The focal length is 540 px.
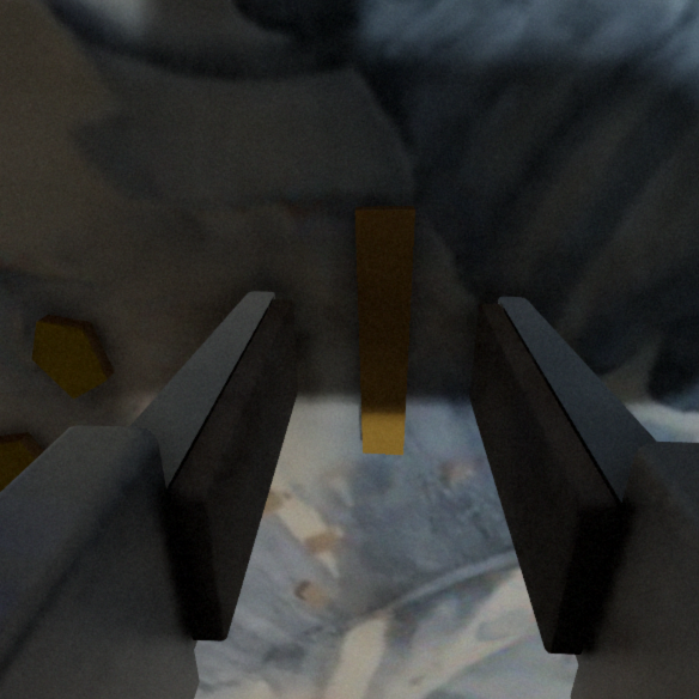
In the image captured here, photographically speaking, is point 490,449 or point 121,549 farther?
point 490,449

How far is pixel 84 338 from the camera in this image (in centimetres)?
9.7

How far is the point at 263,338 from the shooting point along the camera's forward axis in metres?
0.072

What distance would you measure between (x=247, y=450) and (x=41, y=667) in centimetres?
3.1

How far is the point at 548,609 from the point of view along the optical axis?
1.92 inches

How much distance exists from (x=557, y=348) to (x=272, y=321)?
0.126ft

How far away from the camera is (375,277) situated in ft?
0.293

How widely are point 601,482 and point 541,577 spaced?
0.013 m

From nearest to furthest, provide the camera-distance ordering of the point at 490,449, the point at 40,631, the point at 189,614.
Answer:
the point at 40,631, the point at 189,614, the point at 490,449

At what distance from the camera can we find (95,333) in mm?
100

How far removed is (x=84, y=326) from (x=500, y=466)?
0.075 metres

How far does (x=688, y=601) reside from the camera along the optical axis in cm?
3.2

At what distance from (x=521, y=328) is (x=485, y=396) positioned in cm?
1.2

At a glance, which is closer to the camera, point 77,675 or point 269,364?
point 77,675

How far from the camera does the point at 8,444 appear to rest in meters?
0.107

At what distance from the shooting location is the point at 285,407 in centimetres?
8.1

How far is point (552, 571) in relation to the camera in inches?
1.89

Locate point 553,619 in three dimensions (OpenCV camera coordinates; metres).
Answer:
(0.018, 0.024, 0.047)

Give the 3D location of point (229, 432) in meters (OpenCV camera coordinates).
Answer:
(-0.011, 0.008, 0.051)

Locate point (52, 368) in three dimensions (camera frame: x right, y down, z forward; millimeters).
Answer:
(-54, 3, 100)

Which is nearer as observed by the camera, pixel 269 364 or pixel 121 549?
pixel 121 549

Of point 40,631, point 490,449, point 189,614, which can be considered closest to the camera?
point 40,631
